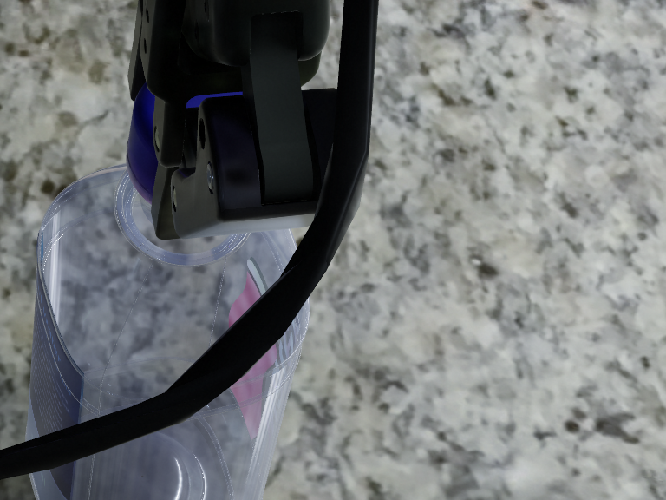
So how far away from us is point (431, 167) in this picture?
Approximately 811 millimeters.

So how far away from us is point (337, 403) in this picture?
Approximately 765 millimeters.

So how far away from us is point (395, 220) in this picture?
Approximately 799 millimeters.

So how far away from us is point (118, 424) in this picture?
Approximately 393 millimeters.

So how far away from us is point (356, 300) in this picture?
Approximately 783 millimeters.

So how far away from us is point (226, 359) in this picture?
Approximately 394 millimeters.

i need the depth for point (549, 239)
It's about 803 millimeters away.

